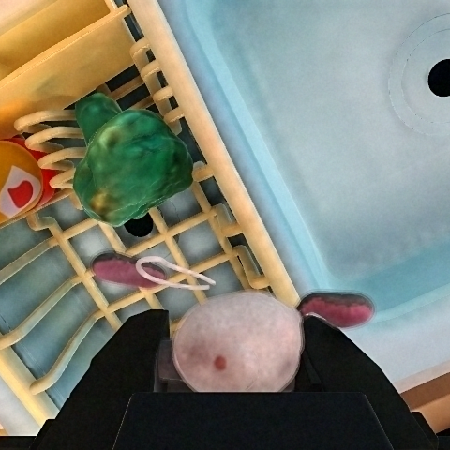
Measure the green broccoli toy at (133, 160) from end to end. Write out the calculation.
Actual size ≈ 4.2 cm
Edge pixels: (83, 159), (193, 162)
Size in pixels = √((193 - 83)² + (162 - 159)²) = 110 px
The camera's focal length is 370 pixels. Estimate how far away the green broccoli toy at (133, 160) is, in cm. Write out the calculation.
Distance = focal length × actual size / size in pixels = 370 × 4.2 / 110 = 14.1 cm
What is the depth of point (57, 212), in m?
0.204
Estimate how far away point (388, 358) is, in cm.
16.4
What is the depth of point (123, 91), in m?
0.165
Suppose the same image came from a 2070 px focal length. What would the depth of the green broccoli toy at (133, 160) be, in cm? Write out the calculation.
Distance = focal length × actual size / size in pixels = 2070 × 4.2 / 110 = 79.0 cm
